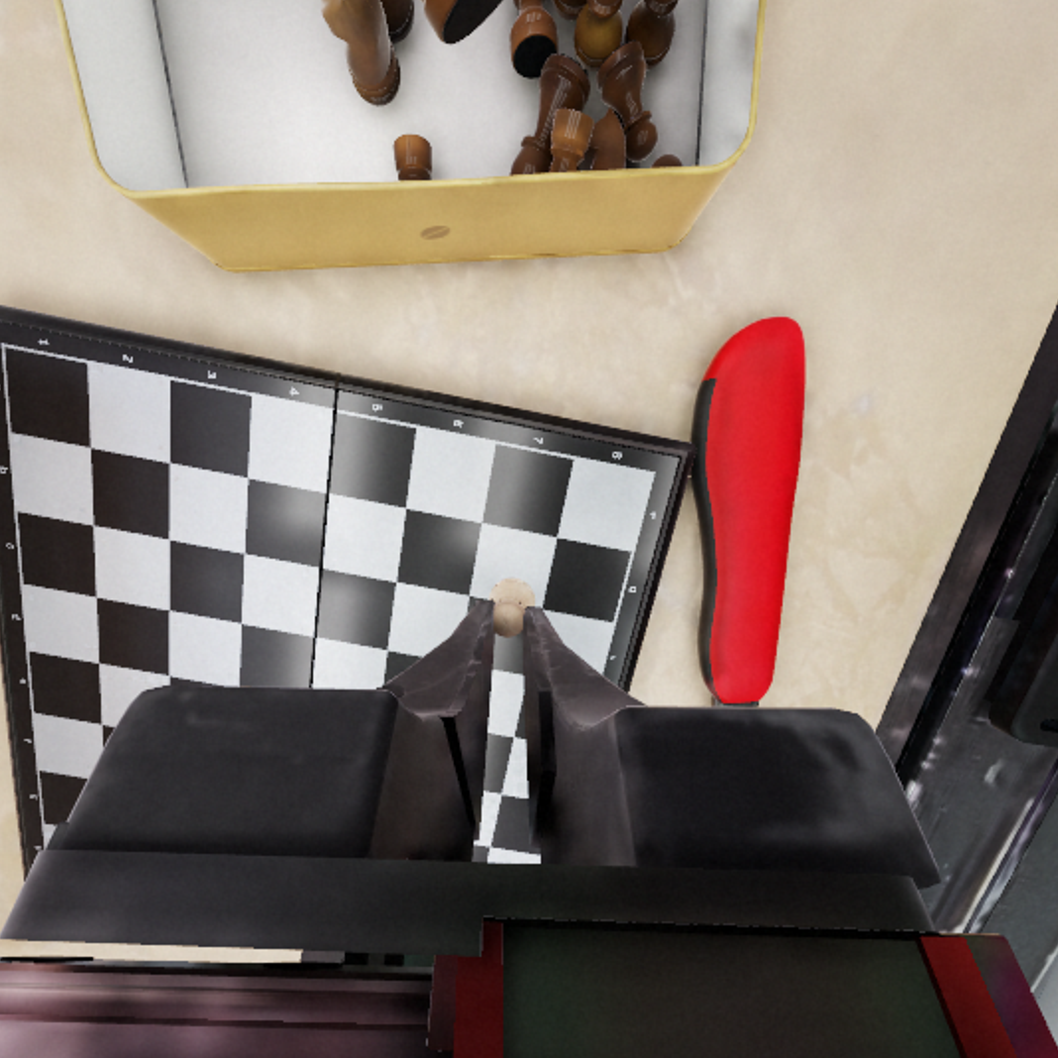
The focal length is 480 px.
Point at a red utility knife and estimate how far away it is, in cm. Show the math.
Position in the image: (757, 502)
Edges: (695, 508), (792, 514)
Apparent size = √((792 - 695)² + (514 - 508)²) = 97 px
Real size ≈ 3.9 cm
Depth = focal length · real size / apparent size = 480 · 3.9 / 97 = 19.3 cm
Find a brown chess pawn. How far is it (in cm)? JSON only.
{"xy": [629, 68], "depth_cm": 15.4}
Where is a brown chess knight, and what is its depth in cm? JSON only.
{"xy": [377, 68], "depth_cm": 15.4}
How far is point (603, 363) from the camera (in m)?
0.195
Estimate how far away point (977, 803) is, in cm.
24.0
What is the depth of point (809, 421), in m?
0.199
